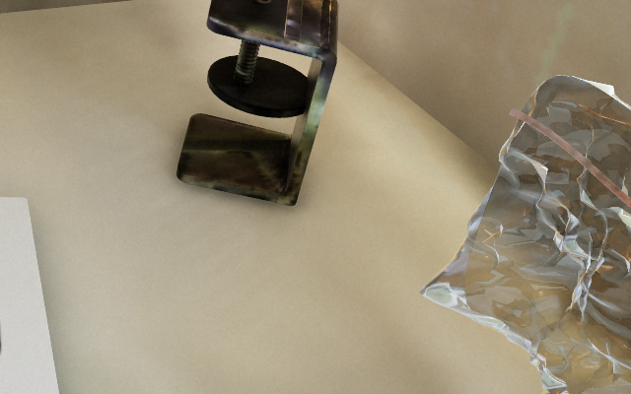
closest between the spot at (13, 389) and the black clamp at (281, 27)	The spot at (13, 389).
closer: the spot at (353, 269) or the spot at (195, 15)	The spot at (353, 269).
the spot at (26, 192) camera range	428 millimetres.
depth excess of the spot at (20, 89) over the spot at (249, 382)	115 millimetres.
